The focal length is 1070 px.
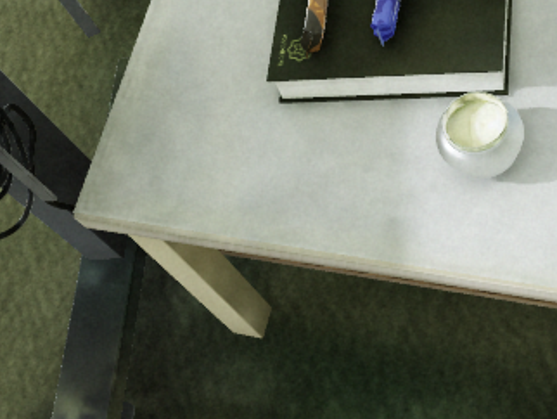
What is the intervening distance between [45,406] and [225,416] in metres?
0.288

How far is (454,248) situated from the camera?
3.352 ft

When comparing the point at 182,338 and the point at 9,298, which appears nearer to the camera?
the point at 182,338

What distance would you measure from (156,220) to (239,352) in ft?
1.474

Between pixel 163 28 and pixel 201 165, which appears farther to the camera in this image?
pixel 163 28

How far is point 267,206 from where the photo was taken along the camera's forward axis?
110.2 centimetres

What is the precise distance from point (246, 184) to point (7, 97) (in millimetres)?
338

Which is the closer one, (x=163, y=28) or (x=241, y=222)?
(x=241, y=222)

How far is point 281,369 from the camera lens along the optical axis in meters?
1.506

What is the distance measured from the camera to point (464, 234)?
1.024 m

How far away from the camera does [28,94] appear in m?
1.861

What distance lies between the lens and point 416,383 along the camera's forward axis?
144.0 cm

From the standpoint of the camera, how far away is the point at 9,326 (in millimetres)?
1673

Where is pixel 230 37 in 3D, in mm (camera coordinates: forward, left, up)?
(1208, 54, 196)

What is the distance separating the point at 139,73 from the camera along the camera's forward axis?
1.227m

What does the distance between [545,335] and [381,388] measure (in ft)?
0.746

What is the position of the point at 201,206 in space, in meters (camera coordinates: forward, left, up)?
(1.127, 0.081, 0.003)
